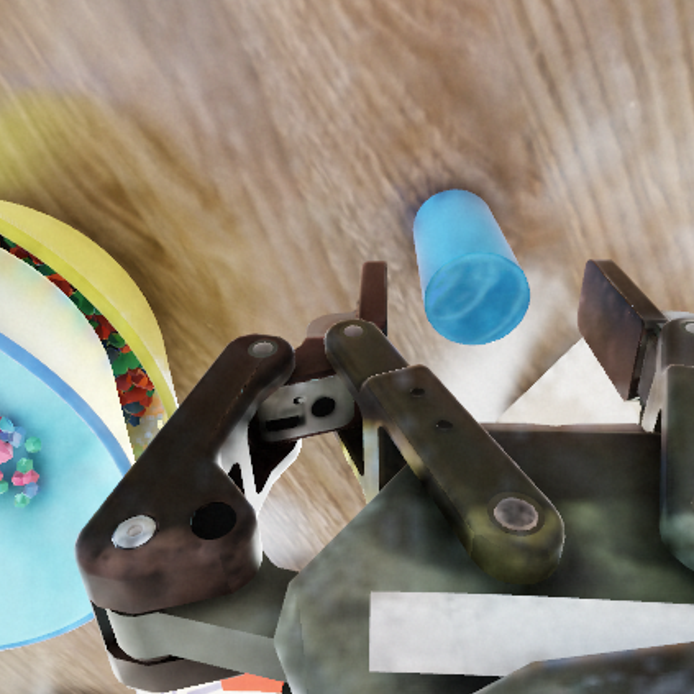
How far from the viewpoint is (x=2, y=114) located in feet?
0.660

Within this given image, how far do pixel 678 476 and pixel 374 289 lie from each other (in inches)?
3.21

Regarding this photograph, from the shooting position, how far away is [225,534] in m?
0.077

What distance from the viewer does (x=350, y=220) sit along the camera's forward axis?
0.215 metres

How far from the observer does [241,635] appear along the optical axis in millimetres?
77

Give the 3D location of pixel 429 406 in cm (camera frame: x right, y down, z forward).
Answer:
(1.3, 0.9, 9.2)

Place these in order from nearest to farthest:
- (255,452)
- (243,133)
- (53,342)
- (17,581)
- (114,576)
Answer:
1. (114,576)
2. (255,452)
3. (53,342)
4. (243,133)
5. (17,581)

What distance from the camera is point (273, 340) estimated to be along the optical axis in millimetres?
120

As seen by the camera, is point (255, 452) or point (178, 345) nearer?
point (255, 452)

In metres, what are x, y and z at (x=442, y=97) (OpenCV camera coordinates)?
(0.032, -0.084, 0.191)

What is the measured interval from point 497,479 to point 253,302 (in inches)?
6.73

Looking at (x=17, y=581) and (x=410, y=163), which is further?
(x=17, y=581)

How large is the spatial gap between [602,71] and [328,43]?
9.0 cm

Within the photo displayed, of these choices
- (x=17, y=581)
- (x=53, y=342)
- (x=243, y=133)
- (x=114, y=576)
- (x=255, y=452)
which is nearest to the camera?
(x=114, y=576)

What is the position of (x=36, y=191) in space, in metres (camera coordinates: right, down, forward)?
(-0.116, -0.059, 0.216)

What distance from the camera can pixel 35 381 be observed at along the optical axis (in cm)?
22.5

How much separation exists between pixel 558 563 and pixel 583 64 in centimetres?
16.9

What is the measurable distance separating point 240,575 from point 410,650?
0.086 feet

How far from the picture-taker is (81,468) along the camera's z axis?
23.4 cm

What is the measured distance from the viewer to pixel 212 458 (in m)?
0.091

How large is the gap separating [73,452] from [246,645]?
190 mm

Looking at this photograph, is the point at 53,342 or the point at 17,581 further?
the point at 17,581

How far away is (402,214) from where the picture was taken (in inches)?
8.38
